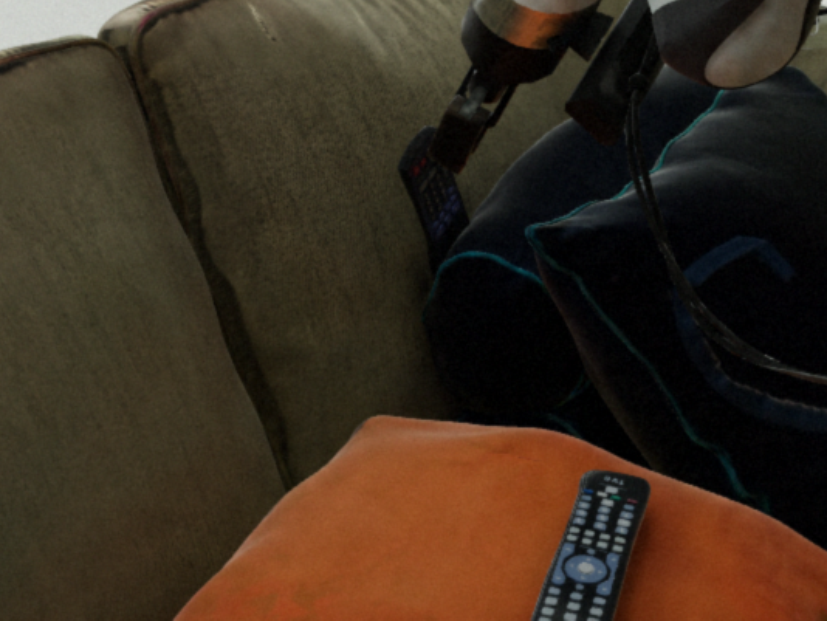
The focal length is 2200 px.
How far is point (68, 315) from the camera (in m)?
1.498
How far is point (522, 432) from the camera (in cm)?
154.0
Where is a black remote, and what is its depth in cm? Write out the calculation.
Pixel: (598, 561)
Opposite edges: (560, 541), (628, 561)
Size in pixels = √((628 − 560)² + (561 − 541)²) = 71 px
Physical size ≈ 4.4 cm
Distance = focal length × physical size ÷ size in pixels = 2200 × 4.4 ÷ 71 = 136.3 cm
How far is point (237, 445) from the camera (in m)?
1.617
